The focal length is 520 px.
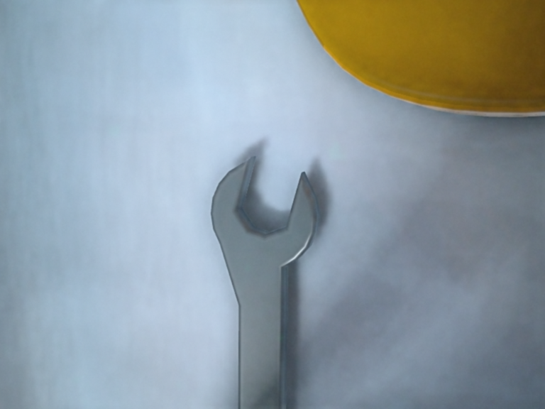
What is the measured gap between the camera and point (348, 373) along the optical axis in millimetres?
85

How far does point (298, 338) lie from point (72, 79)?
64 millimetres

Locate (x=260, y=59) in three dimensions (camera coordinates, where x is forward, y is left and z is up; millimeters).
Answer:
(84, 2, 23)

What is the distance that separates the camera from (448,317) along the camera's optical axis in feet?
0.256

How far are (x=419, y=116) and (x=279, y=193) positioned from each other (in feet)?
0.083

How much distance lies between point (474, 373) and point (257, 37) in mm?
62

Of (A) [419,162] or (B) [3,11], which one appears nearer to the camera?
(A) [419,162]

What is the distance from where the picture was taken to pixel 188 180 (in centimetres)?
9.2

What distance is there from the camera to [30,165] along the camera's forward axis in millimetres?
105

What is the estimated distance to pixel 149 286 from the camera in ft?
0.324

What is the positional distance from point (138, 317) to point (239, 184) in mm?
37

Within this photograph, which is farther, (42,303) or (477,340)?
(42,303)

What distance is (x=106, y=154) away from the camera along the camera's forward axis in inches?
3.88

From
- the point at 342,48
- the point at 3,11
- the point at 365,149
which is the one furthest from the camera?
the point at 3,11

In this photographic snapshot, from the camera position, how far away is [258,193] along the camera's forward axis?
87mm

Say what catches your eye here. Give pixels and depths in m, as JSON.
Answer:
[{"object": "small spanner", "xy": [251, 282], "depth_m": 0.085}]

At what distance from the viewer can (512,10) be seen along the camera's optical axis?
2.00 inches

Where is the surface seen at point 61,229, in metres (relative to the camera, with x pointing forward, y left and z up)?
(0.105, 0.043, -0.005)
